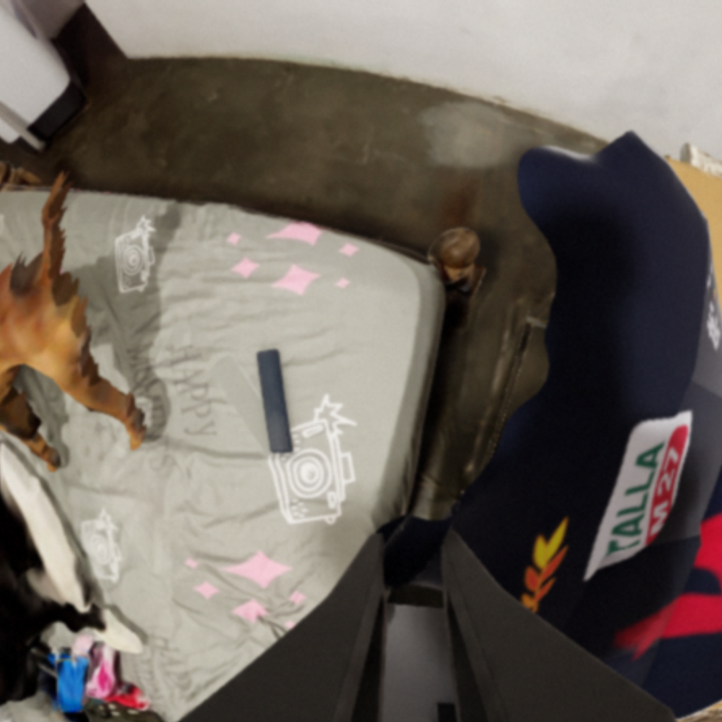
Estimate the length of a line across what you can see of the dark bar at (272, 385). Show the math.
Actual span ≈ 16.5 cm
Opposite edges: (267, 349), (282, 453)
Span in the image = √((282 − 267)² + (453 − 349)²) = 105 px
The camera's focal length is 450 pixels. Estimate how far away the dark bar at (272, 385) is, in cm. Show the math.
Distance from the camera = focal length × actual span / span in the image = 450 × 16.5 / 105 = 70.7 cm
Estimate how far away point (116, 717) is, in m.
0.637
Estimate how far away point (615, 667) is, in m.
0.220
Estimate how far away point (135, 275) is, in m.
0.725
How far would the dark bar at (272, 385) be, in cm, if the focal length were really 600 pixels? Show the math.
Distance from the camera = focal length × actual span / span in the image = 600 × 16.5 / 105 = 94.3 cm
